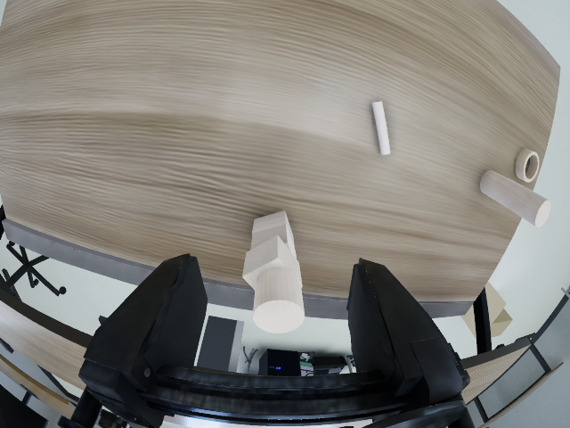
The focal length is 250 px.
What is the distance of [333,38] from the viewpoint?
168mm

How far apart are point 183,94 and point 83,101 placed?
117 millimetres

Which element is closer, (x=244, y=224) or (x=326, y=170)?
(x=326, y=170)

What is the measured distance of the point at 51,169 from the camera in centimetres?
20.0

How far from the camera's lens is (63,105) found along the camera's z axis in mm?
172

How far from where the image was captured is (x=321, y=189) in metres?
0.226

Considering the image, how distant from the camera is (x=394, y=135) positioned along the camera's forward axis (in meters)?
0.205

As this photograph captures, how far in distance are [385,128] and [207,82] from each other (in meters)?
0.156

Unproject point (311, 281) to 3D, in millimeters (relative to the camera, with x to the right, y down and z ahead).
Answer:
(30, 76, 272)

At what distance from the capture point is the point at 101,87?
17.2cm

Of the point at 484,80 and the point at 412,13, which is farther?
the point at 484,80

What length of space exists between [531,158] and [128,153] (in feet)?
1.570

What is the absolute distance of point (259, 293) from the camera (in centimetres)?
13.5

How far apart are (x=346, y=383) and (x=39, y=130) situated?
0.358m

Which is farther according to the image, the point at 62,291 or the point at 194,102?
the point at 62,291

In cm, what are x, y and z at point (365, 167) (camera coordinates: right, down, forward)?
(7.4, -4.3, 21.8)

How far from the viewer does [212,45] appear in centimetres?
16.7

